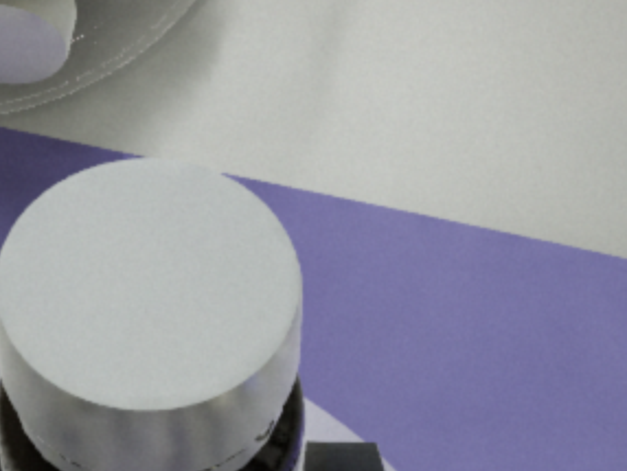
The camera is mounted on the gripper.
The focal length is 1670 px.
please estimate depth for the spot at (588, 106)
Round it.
28 cm
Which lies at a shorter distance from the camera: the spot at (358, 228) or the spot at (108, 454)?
the spot at (108, 454)
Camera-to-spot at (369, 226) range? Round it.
26 cm
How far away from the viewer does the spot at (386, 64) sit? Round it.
28 cm
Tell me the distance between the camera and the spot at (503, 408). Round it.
25 cm
